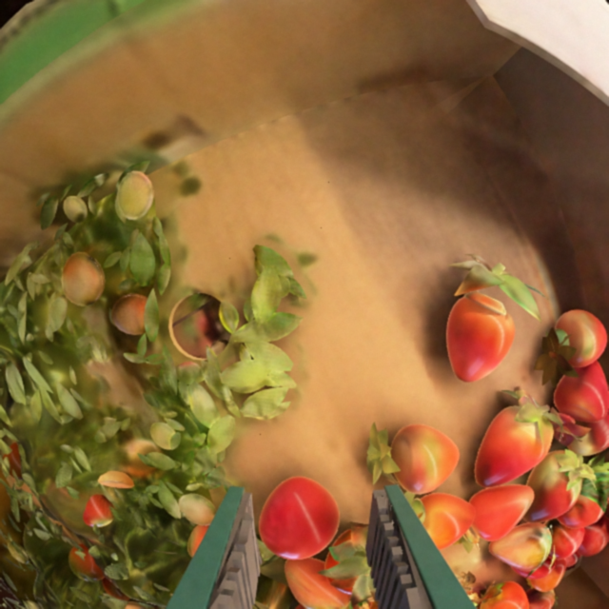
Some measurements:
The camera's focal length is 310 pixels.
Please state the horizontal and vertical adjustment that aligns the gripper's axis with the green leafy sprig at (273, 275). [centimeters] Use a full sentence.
The in-plane displacement from the gripper axis to the green leafy sprig at (273, 275) amounts to 1.1 cm left and 6.9 cm up.
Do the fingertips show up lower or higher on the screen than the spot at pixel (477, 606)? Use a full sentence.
The fingertips are higher in the image.
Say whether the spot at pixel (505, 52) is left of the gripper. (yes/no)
No
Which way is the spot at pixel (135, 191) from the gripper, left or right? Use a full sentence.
With respect to the fingers, the spot at pixel (135, 191) is located on the left.
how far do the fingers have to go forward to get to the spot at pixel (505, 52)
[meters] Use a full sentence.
Counting only the direction the gripper points, the spot at pixel (505, 52) is ahead of the jaw tips by 0.007 m.
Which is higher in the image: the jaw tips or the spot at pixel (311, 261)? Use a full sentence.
In the image, the spot at pixel (311, 261) appears higher than the jaw tips.
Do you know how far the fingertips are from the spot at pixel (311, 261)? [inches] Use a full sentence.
Distance from the claw tips to the spot at pixel (311, 261) is estimated at 3.1 in.
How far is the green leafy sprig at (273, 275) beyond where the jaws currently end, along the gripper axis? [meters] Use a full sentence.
The axial distance from the jaws to the green leafy sprig at (273, 275) is 0.018 m.
